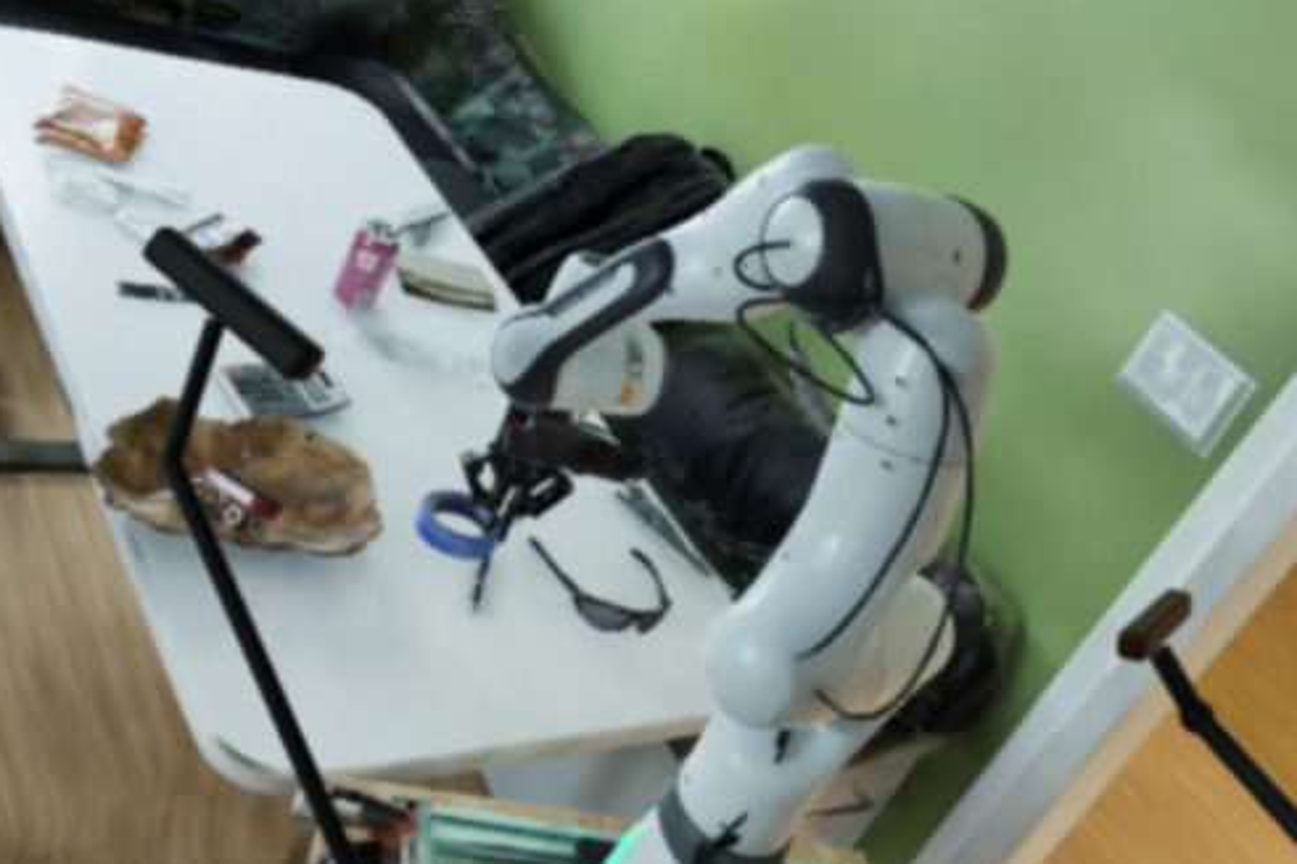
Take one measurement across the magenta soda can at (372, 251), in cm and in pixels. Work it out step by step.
True span: about 13.3 cm
Edges: (350, 306), (385, 220)
Apparent span = sqrt((385 - 350)^2 + (306 - 220)^2) = 93 px
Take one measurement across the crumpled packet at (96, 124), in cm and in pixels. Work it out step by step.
True span: about 15.2 cm
Edges: (42, 110), (145, 137)
Apparent span = sqrt((145 - 42)^2 + (137 - 110)^2) = 106 px
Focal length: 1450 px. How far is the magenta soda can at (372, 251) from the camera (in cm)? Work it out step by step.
Distance from the camera = focal length * true span / apparent span = 1450 * 13.3 / 93 = 207.4 cm
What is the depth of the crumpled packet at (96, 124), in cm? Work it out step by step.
Distance from the camera = focal length * true span / apparent span = 1450 * 15.2 / 106 = 207.9 cm
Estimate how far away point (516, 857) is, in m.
1.337
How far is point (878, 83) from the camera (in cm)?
255.5
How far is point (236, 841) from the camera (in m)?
2.156
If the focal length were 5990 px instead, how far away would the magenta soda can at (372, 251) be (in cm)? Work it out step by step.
Distance from the camera = focal length * true span / apparent span = 5990 * 13.3 / 93 = 856.6 cm
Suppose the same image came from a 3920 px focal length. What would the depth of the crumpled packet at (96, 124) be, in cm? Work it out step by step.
Distance from the camera = focal length * true span / apparent span = 3920 * 15.2 / 106 = 562.1 cm
